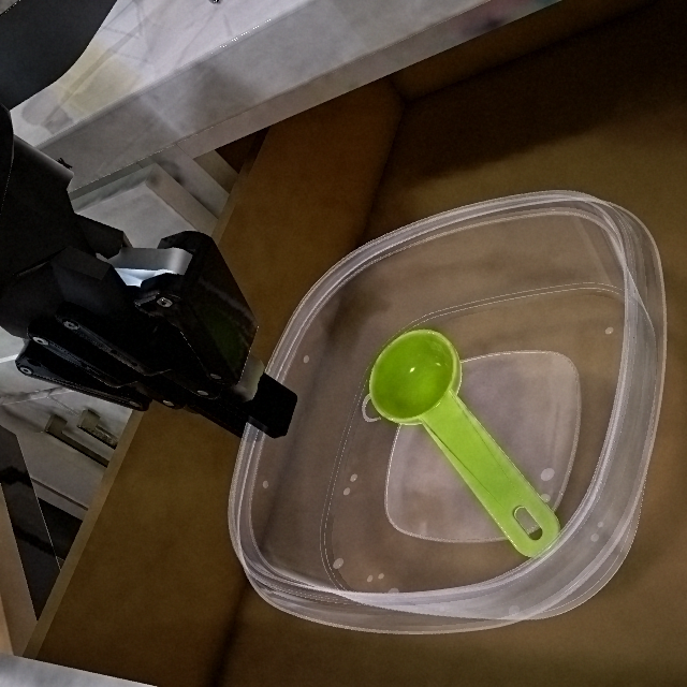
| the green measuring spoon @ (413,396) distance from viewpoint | 0.356 meters |
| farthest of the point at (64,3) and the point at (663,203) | The point at (64,3) |
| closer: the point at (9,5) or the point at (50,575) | The point at (50,575) |
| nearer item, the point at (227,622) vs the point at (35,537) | The point at (227,622) |
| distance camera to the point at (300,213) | 0.553 meters |
